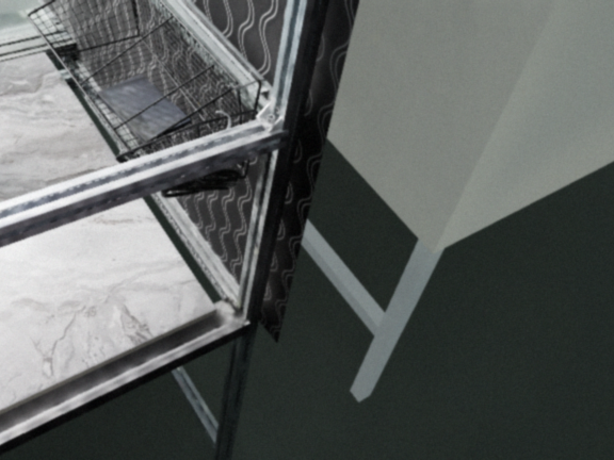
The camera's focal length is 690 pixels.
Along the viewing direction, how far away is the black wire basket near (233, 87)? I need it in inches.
32 in.
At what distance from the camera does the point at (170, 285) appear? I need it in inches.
44 in.
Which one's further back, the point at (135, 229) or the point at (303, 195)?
The point at (135, 229).
